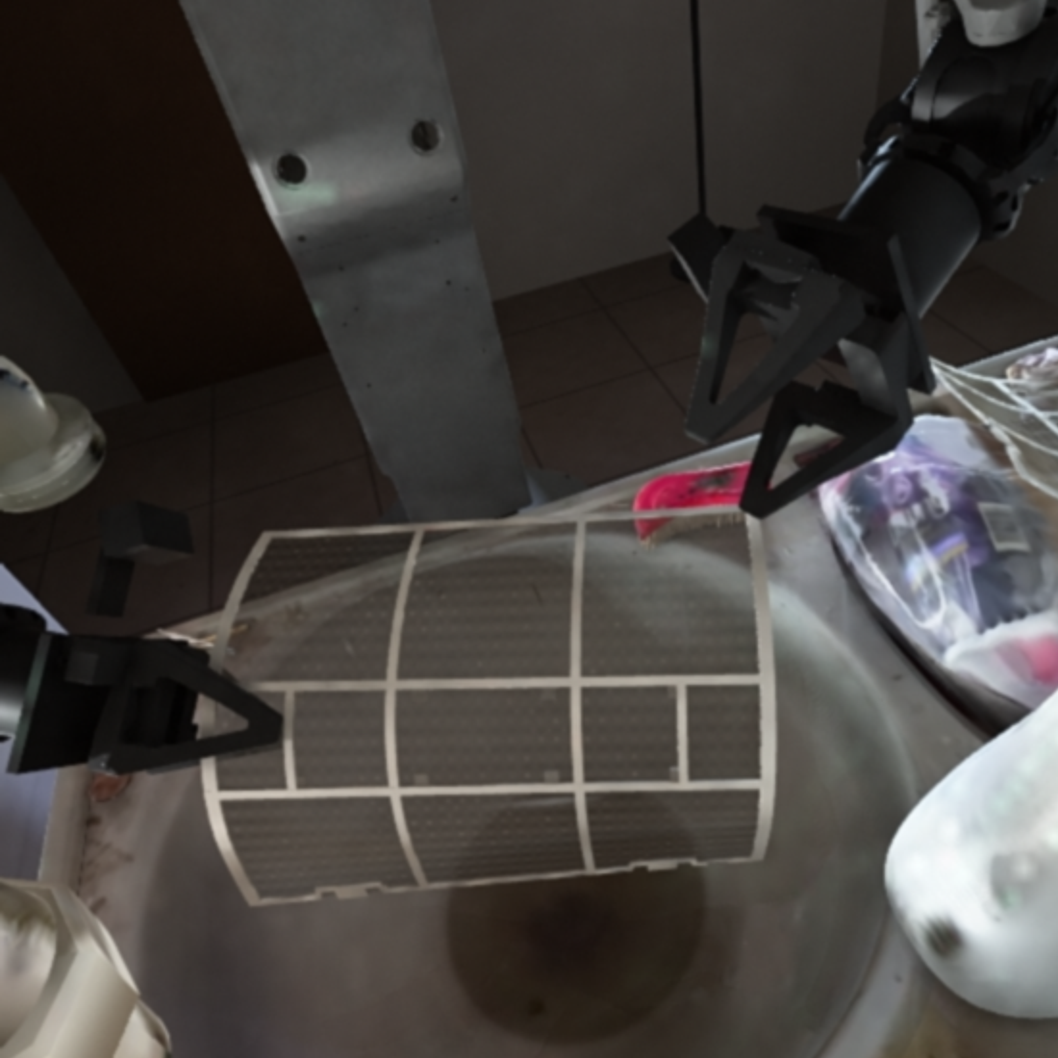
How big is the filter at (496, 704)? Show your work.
True size ≈ 25.0 cm
Endpoints: (282, 717), (774, 688)
Apparent size = √((774 - 282)² + (717 - 688)²) = 493 px
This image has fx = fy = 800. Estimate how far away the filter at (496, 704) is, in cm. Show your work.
Distance from the camera = focal length × true size / apparent size = 800 × 25.0 / 493 = 40.6 cm
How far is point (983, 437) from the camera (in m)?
0.56
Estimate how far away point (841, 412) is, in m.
0.39
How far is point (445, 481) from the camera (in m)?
1.03
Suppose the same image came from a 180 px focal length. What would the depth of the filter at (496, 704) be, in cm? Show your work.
Distance from the camera = focal length × true size / apparent size = 180 × 25.0 / 493 = 9.1 cm
